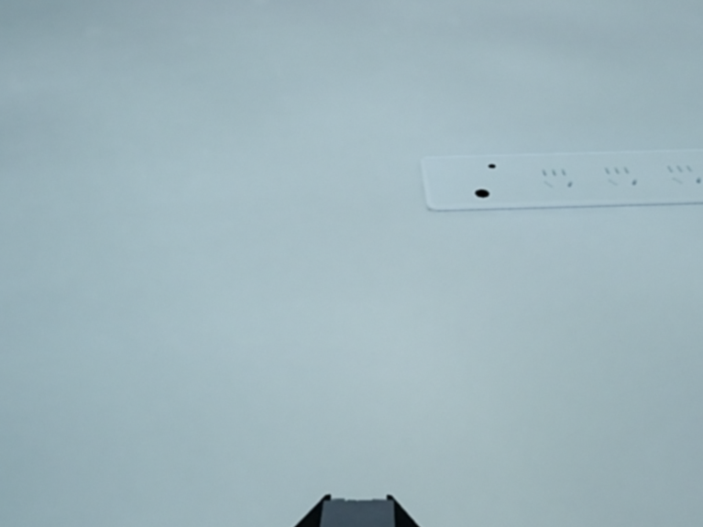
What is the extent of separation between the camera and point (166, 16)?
2.188ft

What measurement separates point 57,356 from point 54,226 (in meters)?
0.111

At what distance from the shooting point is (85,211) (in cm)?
40.4

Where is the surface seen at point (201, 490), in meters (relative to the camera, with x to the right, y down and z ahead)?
(-0.059, 0.090, 0.253)

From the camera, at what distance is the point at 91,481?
25.9cm

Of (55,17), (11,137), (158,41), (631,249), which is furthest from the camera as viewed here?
(55,17)

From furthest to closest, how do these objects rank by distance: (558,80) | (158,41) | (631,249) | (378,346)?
(158,41), (558,80), (631,249), (378,346)

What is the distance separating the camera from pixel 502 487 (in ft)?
0.814

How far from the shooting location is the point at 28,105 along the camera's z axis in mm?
519

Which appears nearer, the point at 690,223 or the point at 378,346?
the point at 378,346

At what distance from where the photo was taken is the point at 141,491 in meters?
0.254

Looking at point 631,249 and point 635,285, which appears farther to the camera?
point 631,249

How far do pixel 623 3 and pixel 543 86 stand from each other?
0.759 ft

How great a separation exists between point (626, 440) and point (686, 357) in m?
0.062

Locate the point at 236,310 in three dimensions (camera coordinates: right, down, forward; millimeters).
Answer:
(-59, 24, 331)

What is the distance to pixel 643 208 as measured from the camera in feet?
1.263

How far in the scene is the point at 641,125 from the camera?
0.463m

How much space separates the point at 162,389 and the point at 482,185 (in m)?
0.230

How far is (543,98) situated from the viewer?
0.501 m

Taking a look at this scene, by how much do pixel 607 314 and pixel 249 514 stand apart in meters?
0.197

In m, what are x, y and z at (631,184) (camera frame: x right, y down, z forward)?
(0.178, -0.050, 0.399)

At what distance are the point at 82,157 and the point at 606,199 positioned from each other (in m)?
0.354

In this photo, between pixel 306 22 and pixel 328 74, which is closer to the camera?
pixel 328 74
